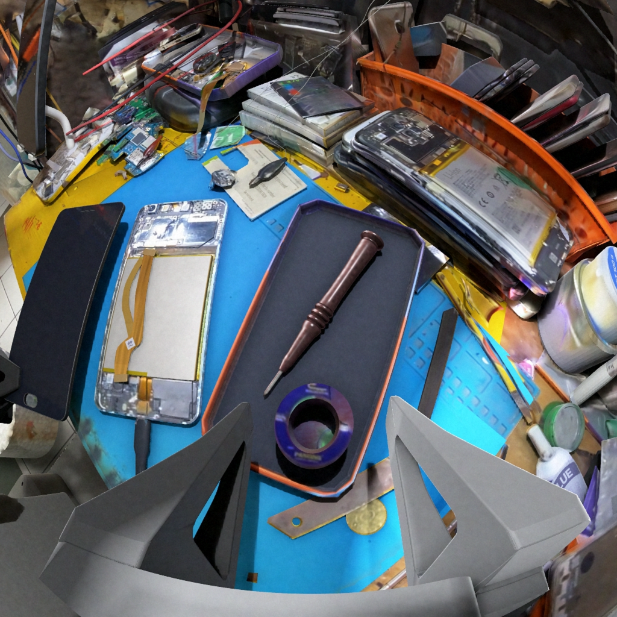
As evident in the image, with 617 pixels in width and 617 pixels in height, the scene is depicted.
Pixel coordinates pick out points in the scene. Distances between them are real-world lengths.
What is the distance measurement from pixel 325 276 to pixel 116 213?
0.162m

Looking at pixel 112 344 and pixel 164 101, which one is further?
pixel 164 101

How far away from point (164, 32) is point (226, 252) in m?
0.339

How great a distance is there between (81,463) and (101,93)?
72.7 cm

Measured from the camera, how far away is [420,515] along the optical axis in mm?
79

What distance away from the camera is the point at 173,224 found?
0.216 m

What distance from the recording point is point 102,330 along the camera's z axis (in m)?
0.193

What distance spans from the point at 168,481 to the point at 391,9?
0.345m

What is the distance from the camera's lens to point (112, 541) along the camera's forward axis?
35mm

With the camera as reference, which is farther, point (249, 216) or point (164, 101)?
point (164, 101)

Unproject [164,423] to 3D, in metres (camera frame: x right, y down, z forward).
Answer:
(-0.088, 0.070, 0.171)

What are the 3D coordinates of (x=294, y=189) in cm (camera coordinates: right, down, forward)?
(-1.0, -9.1, 23.0)

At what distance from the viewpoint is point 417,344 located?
0.616ft

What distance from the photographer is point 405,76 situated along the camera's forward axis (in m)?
0.196

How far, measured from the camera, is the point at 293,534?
14.4 centimetres

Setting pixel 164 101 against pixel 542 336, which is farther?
pixel 164 101

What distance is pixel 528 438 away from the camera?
164 millimetres
